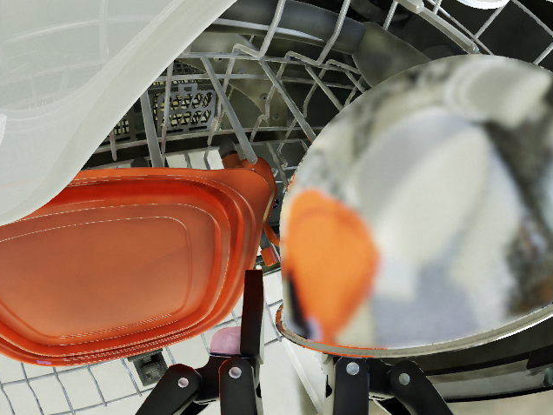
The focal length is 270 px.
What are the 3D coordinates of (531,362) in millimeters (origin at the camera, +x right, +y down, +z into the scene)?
(201, 121, 115)

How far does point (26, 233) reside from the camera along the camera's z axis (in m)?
0.069

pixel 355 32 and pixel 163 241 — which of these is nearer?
pixel 163 241

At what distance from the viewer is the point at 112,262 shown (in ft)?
0.347

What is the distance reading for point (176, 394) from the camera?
0.070 metres

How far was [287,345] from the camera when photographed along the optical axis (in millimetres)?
390

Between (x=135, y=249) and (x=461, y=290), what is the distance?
0.119 meters

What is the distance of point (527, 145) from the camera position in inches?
1.44

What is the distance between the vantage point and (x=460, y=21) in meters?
0.485

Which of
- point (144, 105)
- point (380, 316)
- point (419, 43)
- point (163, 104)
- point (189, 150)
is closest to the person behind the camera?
point (380, 316)

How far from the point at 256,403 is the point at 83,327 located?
0.134 metres

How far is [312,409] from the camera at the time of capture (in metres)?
0.360

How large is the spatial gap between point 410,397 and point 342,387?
25mm

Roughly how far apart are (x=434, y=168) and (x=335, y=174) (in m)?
0.027

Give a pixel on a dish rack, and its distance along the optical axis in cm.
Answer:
(243, 72), 20.4 cm

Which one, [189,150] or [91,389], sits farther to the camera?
[91,389]

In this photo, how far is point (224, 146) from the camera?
228mm

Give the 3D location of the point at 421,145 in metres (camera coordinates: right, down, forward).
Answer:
(0.031, -0.014, 0.051)
